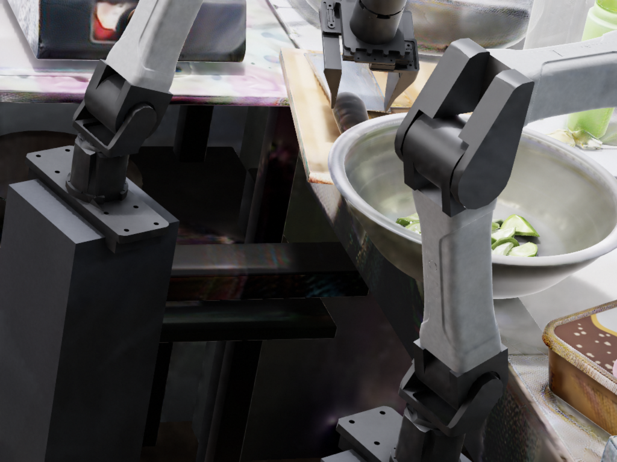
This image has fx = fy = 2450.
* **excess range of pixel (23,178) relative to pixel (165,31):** 0.71 meters
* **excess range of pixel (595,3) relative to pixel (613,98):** 0.82 meters
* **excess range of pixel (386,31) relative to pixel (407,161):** 0.71 meters
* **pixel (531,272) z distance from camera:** 2.61 meters
